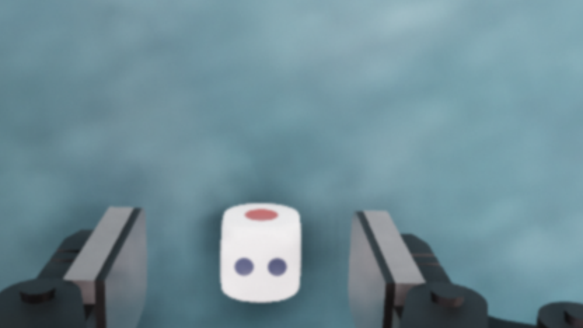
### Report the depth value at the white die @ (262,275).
155 millimeters

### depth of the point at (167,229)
170 millimeters

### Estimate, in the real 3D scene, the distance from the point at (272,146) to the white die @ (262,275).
30 millimeters

